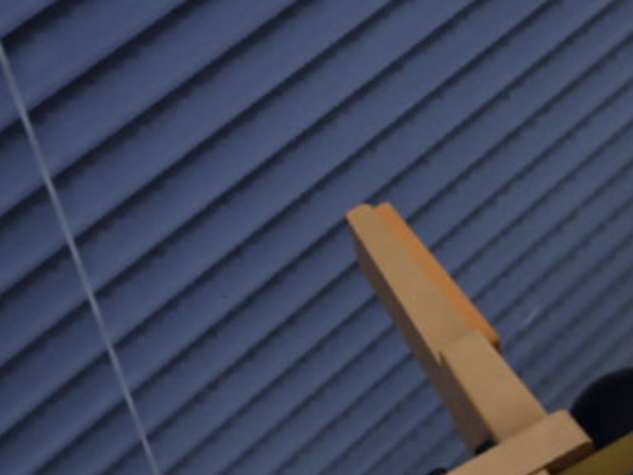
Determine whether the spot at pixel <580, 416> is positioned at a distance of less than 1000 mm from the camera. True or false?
true
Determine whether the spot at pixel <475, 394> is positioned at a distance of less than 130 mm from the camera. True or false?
false
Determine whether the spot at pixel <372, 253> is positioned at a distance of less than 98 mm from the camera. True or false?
false
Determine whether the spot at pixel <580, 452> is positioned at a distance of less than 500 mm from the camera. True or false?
true
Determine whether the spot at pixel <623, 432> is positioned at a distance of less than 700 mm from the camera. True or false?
true
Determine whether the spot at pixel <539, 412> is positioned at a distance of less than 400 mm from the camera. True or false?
true
